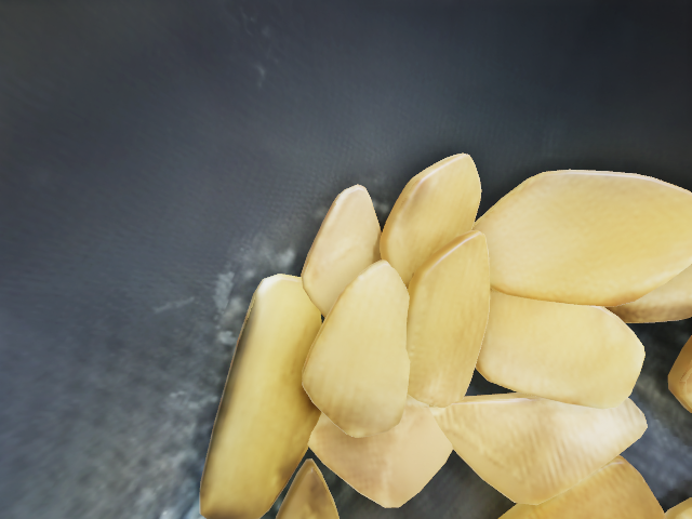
<question>From the camera, how far is the potato slice at (546, 457)?</question>
<answer>About 7.8 cm.</answer>
<question>Camera-to-surface at (385, 505) range?</question>
<answer>About 7.3 cm.</answer>
<question>dist the surface at (301, 224) to the potato slice at (546, 457)?</question>
<answer>About 11.1 cm.</answer>
<question>Quick one: depth of the surface at (301, 224)?</question>
<answer>About 8.2 cm.</answer>
<question>Find the distance between the surface at (424, 467) and the camera.</question>
<answer>About 7.7 cm.</answer>
<question>Quick one: depth of the surface at (604, 175)?</question>
<answer>About 7.5 cm.</answer>
